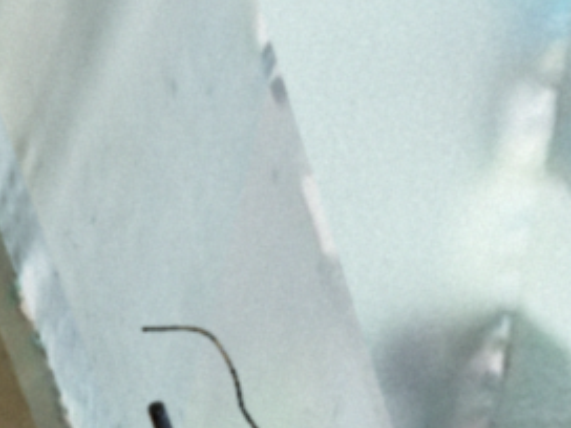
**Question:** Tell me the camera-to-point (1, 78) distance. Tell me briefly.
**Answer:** 4.30 m.

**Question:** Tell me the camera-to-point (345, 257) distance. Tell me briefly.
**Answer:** 5.91 m.

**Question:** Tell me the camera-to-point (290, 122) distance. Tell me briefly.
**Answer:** 5.13 m.

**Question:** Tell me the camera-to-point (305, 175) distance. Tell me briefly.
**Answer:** 5.16 m.

